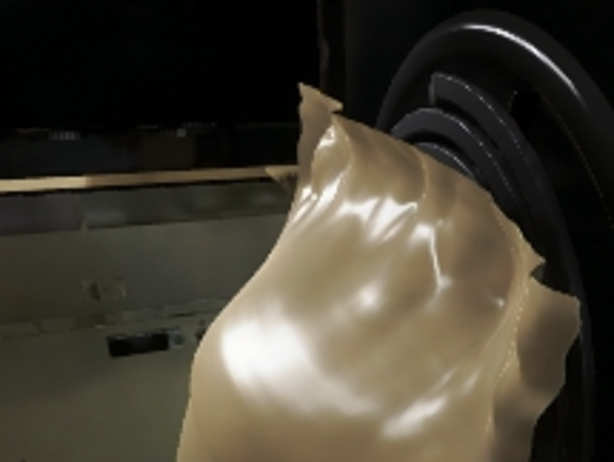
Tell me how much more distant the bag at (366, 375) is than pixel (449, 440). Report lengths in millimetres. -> 32
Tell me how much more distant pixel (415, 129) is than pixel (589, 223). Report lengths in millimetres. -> 33
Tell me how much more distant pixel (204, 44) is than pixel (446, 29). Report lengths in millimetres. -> 274
